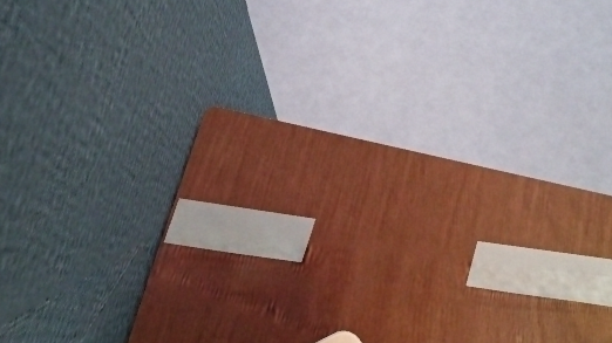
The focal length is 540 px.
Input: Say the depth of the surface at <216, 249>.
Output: Approximately 35.2 cm
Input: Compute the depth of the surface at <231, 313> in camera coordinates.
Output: Approximately 34.1 cm
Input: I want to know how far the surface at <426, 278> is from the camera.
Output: Approximately 34.1 cm
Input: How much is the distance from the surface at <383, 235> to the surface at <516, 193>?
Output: Approximately 9.1 cm
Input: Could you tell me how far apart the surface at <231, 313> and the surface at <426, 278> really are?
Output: Approximately 12.4 cm
